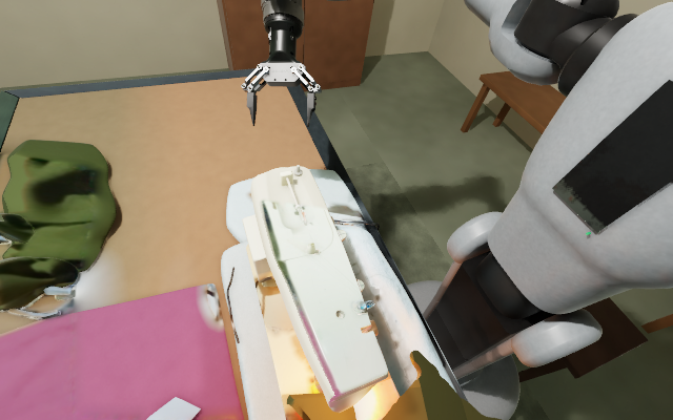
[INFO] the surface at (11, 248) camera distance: 27 inches.
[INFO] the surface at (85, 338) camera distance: 23 inches.
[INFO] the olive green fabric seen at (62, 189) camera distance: 30 inches.
